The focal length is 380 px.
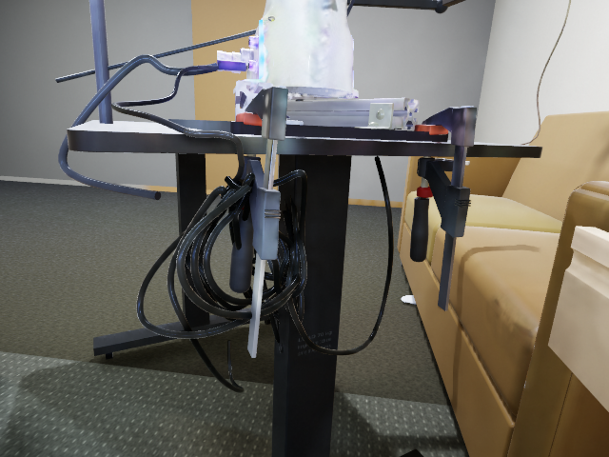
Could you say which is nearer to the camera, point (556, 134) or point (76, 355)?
point (76, 355)

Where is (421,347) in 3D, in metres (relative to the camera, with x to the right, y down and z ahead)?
(0.427, 0.438, 1.376)

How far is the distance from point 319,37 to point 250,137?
0.221 metres

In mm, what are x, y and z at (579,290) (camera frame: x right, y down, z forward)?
(261, 59, 355)

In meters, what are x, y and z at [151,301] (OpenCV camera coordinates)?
(-0.665, 0.317, 1.634)

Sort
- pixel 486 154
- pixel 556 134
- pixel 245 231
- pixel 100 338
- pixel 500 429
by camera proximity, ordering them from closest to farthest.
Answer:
pixel 245 231, pixel 486 154, pixel 500 429, pixel 100 338, pixel 556 134

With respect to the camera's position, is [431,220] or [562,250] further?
[431,220]

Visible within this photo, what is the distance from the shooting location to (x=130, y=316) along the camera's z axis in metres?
1.497

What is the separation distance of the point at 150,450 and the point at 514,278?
0.914 meters

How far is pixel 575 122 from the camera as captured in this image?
1.575 m

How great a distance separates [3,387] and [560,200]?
1.970m

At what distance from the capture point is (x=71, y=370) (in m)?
1.152

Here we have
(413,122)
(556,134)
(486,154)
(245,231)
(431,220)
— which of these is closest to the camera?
(245,231)

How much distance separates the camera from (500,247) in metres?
1.006

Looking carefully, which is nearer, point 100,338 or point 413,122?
point 413,122

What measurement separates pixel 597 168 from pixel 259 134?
4.645 feet

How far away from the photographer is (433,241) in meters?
1.349

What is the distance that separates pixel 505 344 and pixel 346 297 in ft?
3.605

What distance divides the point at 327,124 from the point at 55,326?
1360mm

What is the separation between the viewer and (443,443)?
3.113ft

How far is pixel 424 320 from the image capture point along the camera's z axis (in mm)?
1363

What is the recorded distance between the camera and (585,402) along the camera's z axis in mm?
496

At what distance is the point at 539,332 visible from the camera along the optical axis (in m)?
0.579
